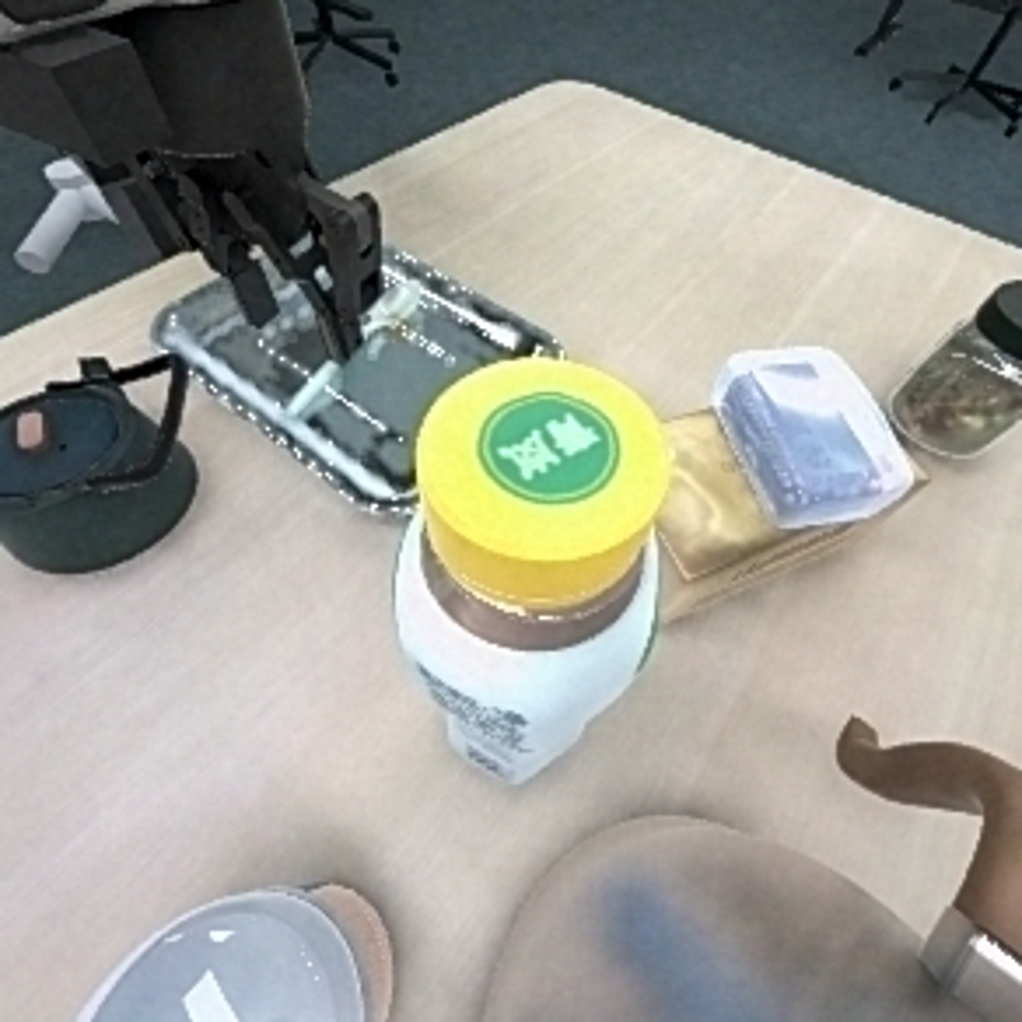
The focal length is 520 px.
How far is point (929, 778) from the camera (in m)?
0.16
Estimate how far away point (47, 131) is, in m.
0.16
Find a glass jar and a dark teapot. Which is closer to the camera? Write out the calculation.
Glass jar: pixel (992, 397), depth ≈ 31.5 cm
Dark teapot: pixel (113, 519), depth ≈ 26.4 cm
Depths: 26.4 < 31.5
Answer: dark teapot
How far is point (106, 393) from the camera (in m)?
0.28
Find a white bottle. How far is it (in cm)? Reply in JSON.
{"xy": [579, 652], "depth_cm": 9.5}
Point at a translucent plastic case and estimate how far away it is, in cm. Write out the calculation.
Position in the image: (771, 404)
Edges: (769, 350), (851, 520)
Span in pixels = √((851 − 769)² + (520 − 350)²) = 189 px
Real span ≈ 9.2 cm
Depth = focal length × real span ÷ span in pixels = 520 × 9.2 ÷ 189 = 25.3 cm
